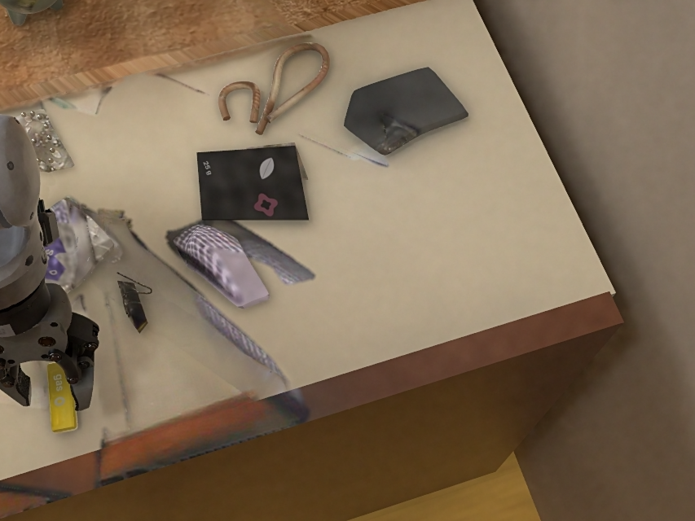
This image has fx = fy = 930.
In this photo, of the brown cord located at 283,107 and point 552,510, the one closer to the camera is the brown cord located at 283,107.
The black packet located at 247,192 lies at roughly 35 inches from the camera.
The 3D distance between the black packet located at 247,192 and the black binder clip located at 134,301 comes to 6 inches.
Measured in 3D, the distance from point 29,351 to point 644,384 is 23 inches.
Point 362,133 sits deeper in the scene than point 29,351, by 7 inches.
